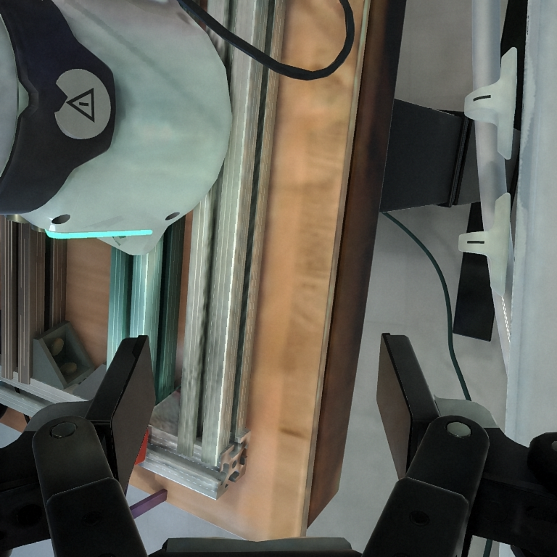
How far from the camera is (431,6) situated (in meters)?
1.151

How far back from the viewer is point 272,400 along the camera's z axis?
17.19 inches

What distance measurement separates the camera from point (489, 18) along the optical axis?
0.398 meters

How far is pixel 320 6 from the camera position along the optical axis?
37.7 centimetres

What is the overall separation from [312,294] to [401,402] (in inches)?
10.76

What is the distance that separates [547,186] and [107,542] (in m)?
0.230

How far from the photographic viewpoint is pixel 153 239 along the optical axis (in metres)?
0.414

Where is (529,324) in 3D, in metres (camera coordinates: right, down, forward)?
(0.111, 0.020, 0.267)

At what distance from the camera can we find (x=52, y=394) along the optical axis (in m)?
0.503

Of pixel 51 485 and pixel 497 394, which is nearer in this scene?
pixel 51 485

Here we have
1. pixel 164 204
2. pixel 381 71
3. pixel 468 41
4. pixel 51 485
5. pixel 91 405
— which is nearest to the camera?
pixel 51 485

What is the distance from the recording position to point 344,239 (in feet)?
1.396

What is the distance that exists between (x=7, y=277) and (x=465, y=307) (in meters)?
0.777

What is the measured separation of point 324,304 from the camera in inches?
15.92

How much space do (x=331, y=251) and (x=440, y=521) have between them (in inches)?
12.18

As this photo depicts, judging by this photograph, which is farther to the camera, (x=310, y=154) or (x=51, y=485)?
(x=310, y=154)

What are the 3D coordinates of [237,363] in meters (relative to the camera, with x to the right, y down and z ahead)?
(-0.029, 0.061, 0.435)
